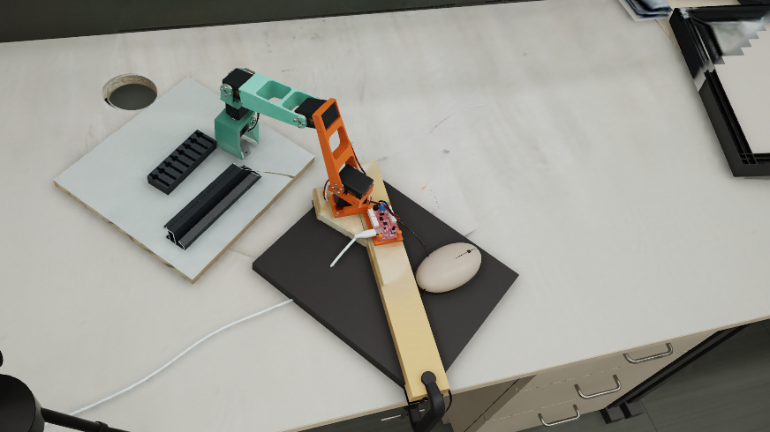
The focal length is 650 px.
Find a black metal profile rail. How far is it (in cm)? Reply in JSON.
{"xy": [236, 179], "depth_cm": 95.9}
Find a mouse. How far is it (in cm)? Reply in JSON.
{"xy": [437, 279], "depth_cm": 90.3}
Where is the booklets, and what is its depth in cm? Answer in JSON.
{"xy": [653, 5], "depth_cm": 135.0}
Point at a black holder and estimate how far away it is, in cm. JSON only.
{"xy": [199, 145], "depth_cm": 98.7}
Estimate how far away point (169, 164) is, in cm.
96.8
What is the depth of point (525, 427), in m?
1.557
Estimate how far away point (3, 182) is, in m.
0.946
